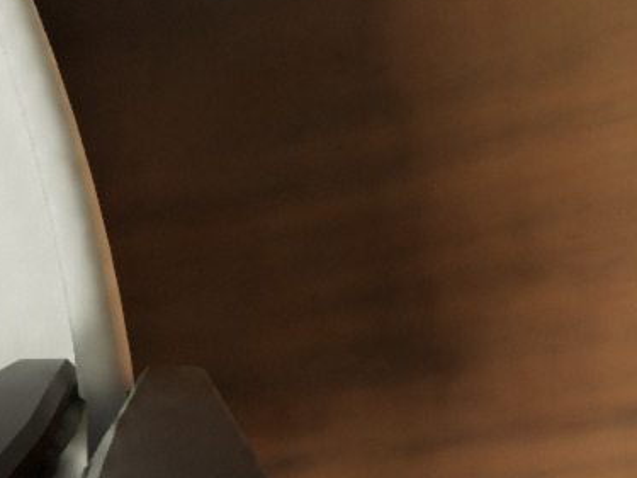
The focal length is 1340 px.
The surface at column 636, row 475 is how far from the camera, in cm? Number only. 11.1
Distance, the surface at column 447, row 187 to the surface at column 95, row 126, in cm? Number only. 3.4
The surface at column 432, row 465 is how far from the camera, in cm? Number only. 11.5
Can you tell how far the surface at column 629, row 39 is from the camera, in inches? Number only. 4.5
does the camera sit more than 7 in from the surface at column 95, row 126 No
